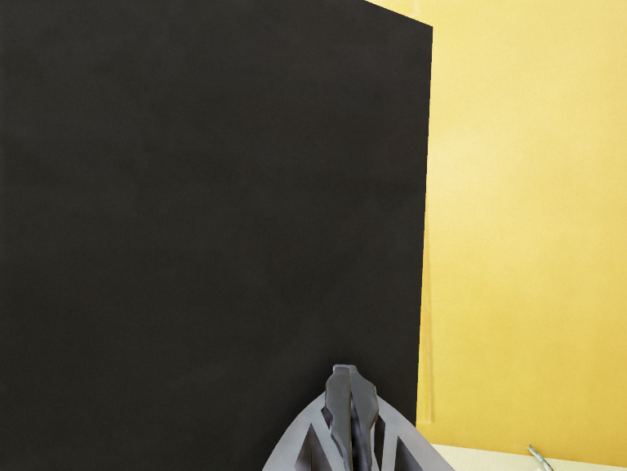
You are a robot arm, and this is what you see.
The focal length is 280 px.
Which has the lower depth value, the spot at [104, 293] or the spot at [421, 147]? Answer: spot at [104, 293]
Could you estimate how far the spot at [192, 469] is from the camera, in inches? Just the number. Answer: 3.1
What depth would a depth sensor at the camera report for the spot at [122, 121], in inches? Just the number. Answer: 2.8
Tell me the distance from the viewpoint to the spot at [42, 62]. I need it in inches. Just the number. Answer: 2.5
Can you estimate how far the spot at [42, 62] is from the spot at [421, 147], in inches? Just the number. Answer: 4.4
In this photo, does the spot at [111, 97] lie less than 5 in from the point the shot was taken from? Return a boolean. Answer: true
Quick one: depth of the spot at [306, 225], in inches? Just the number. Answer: 3.5
